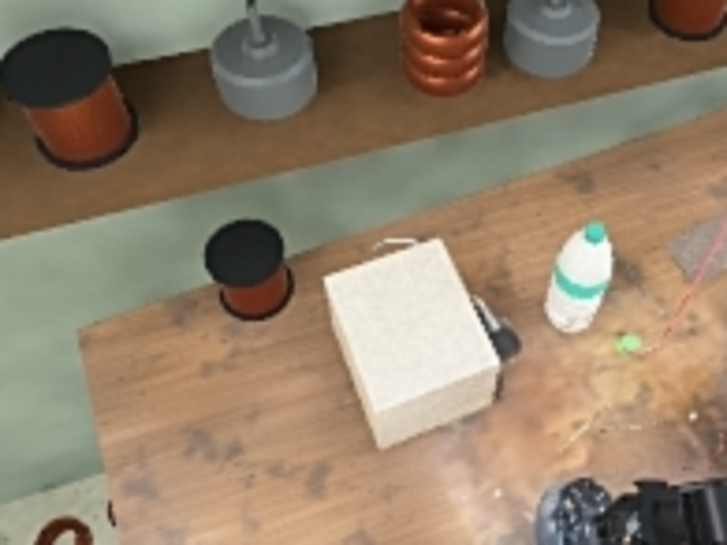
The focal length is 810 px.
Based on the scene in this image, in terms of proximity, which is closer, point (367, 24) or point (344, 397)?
point (367, 24)

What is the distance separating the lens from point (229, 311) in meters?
1.480

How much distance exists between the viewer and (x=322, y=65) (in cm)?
120.2

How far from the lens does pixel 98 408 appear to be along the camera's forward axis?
4.658ft

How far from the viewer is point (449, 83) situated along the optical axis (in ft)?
3.698

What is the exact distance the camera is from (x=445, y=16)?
114.1 centimetres

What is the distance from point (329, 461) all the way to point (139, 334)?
40.1 cm

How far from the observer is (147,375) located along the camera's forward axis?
1.442 metres

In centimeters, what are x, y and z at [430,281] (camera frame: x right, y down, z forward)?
(11.3, 1.1, 129.6)

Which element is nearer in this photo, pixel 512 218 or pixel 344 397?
pixel 344 397

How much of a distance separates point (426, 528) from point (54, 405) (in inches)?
43.62

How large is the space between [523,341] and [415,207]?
1.487ft

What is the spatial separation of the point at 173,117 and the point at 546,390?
73.6cm

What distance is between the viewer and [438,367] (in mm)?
1224

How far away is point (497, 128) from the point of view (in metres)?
1.584

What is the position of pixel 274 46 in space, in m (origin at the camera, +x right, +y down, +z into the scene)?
(-0.114, -0.307, 1.101)

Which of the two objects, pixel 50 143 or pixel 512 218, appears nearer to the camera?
pixel 50 143

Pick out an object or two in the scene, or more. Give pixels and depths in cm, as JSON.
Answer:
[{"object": "metal plate", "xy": [684, 248], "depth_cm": 148.1}, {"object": "plastic water bottle", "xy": [579, 266], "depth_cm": 123.6}, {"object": "beige box", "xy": [415, 334], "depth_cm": 125.3}, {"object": "dark motor end cap", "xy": [564, 539], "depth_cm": 103.3}]
